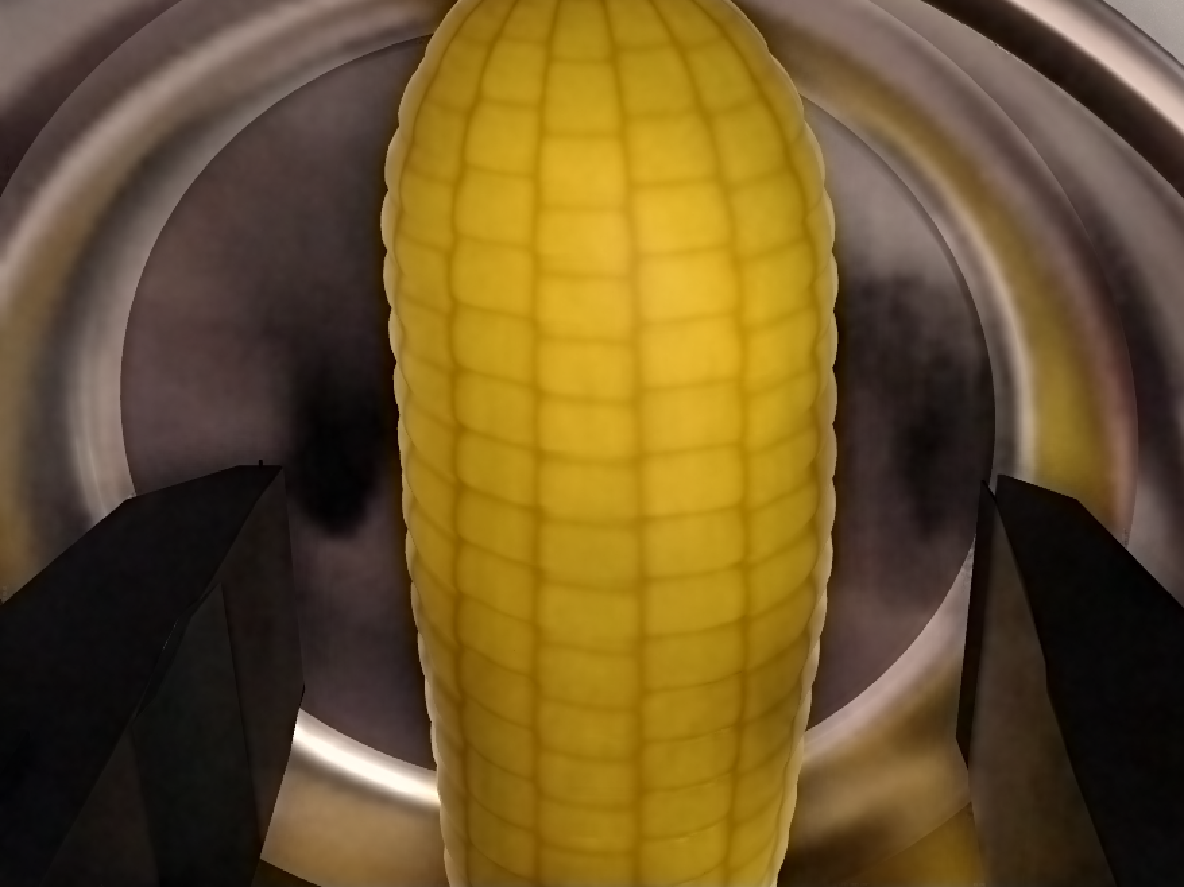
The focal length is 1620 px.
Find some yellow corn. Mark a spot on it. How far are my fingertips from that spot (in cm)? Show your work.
Where the fingertips would meet: at (626, 604), depth ≈ 13.1 cm
Yellow corn: at (599, 104), depth ≈ 9.6 cm
Ahead = object depth - fingertip depth = 9.6 - 13.1 = -3.5 cm
Right of the fingertips ≈ 0.0 cm
Down from the fingertips ≈ -3.4 cm
Distance = √(ahead² + right² + down²) = √((-3.5)² + 0.0² + (-3.4)²) = 4.9 cm
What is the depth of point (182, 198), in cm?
13.0
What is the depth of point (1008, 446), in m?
0.140
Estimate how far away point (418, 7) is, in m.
0.122
